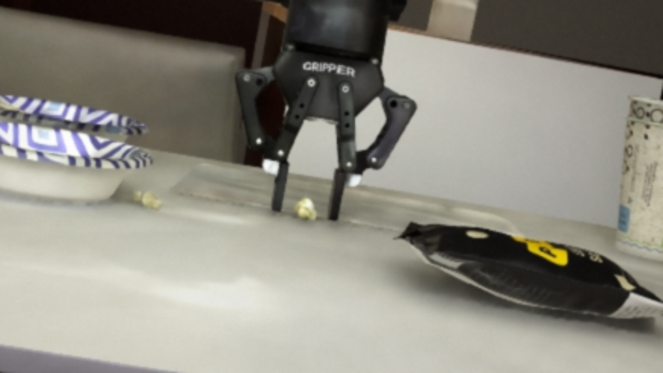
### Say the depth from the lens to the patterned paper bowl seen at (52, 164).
95.2 centimetres.

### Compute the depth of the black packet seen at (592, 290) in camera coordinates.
86.2 centimetres.

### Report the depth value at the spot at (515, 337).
81.0 centimetres.

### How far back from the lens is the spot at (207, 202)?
109.7 centimetres.

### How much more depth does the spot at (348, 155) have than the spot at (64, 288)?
35.1 centimetres.

